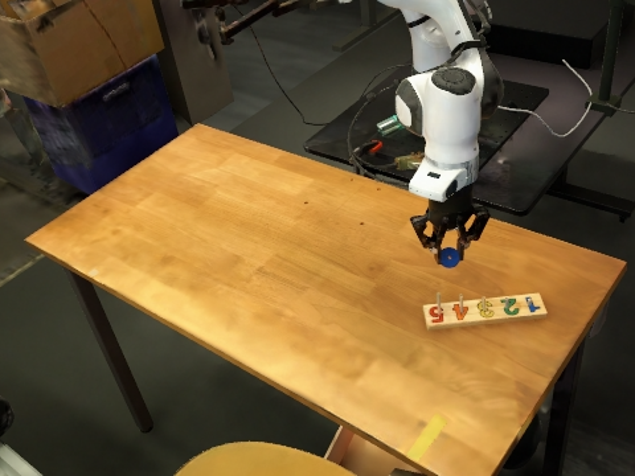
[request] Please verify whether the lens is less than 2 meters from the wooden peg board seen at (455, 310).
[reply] yes
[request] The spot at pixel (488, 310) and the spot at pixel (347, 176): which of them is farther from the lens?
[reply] the spot at pixel (347, 176)
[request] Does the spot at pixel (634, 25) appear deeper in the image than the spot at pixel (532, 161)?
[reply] yes
